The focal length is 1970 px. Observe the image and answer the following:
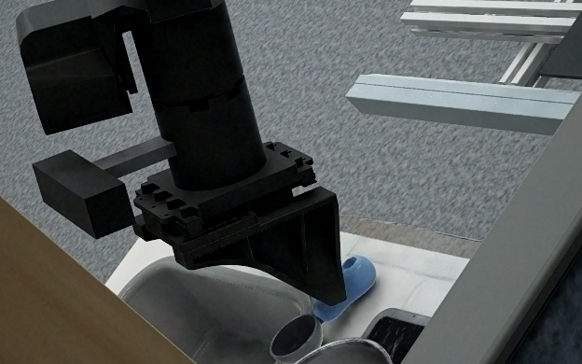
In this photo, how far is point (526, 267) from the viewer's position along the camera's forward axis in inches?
27.24

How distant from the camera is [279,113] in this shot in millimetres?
2900

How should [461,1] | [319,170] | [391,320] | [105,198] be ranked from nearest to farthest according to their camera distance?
[105,198] < [391,320] < [461,1] < [319,170]

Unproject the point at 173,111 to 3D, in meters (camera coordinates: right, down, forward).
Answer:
(-0.068, -0.041, 1.135)

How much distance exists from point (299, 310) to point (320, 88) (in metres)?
1.604

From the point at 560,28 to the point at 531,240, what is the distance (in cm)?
59.3

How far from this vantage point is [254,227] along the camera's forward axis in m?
1.142

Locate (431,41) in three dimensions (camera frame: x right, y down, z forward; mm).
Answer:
(195, -195, 2734)

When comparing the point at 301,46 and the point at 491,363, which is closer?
the point at 491,363

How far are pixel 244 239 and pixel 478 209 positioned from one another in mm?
1271

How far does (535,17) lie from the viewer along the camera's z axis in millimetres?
1298

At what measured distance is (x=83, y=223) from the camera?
111.1 cm

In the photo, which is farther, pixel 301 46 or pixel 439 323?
pixel 301 46

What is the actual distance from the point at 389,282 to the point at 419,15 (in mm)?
263

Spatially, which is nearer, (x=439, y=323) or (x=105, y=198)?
(x=439, y=323)

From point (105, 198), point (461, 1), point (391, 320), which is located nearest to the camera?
point (105, 198)

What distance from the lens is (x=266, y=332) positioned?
1376mm

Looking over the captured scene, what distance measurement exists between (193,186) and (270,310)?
0.196m

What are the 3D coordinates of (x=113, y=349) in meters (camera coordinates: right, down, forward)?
(-0.070, 0.066, 0.770)

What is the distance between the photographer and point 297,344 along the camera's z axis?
4.044 ft

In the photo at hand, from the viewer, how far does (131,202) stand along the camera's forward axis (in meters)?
3.039

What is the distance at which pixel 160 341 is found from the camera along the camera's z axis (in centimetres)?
77.9

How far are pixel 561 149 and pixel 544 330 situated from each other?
74 mm
